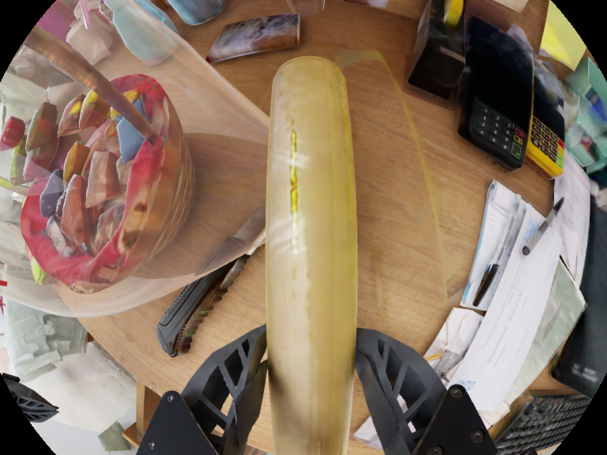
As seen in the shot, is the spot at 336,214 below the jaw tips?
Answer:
no
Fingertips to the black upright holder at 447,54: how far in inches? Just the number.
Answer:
9.4
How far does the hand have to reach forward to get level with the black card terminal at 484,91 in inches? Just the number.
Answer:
3.4
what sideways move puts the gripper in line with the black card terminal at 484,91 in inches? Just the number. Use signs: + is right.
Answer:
6.5
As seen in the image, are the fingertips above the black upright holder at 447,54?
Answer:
no
